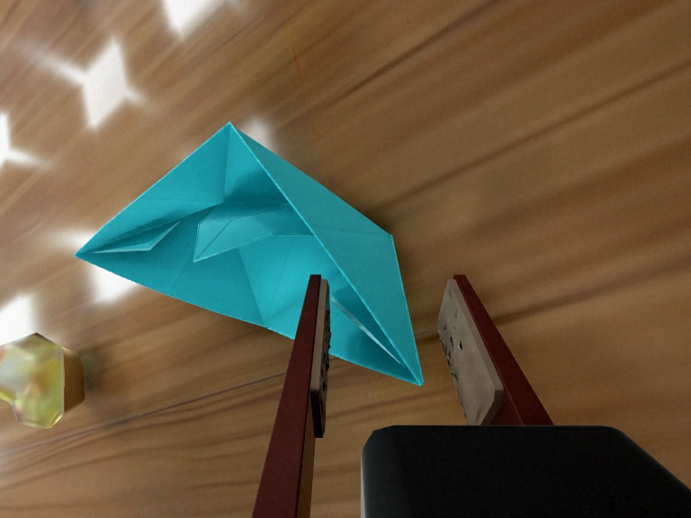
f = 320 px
Prompt: Tell me by how much the small pale yellow wrapper located at (35, 386) is farther from the camera than the surface at (543, 272).
[a] 0.083m
[b] 0.242m
[c] 0.169m
[d] 0.118m
Response: a

Prompt: What distance separates the surface at (115, 254) from the camera?
[a] 0.334m
[b] 0.168m
Response: b

Prompt: Ranking the surface at (257, 81) and the cyan paper boat located at (213, 216) by distance from the camera, which comes out farther?
[a] the surface at (257, 81)
[b] the cyan paper boat located at (213, 216)
Response: a

Prompt: For this image, determine the depth of the surface at (639, 245).
[a] 0.205m
[b] 0.111m
Response: b

Prompt: Say how far the small pale yellow wrapper located at (35, 386) is from the cyan paper boat located at (213, 216).
[a] 0.088m
[b] 0.181m
Response: b

Prompt: What's the distance from my viewpoint to the surface at (551, 126)?
[a] 0.125m
[b] 0.318m
[c] 0.199m
Response: a

Prompt: i need the depth for the surface at (420, 222)
[a] 0.144m
[b] 0.289m
Response: a

Prompt: What's the distance from my viewpoint to the surface at (21, 442)?
[a] 0.139m
[b] 0.069m
[c] 0.281m
Response: c

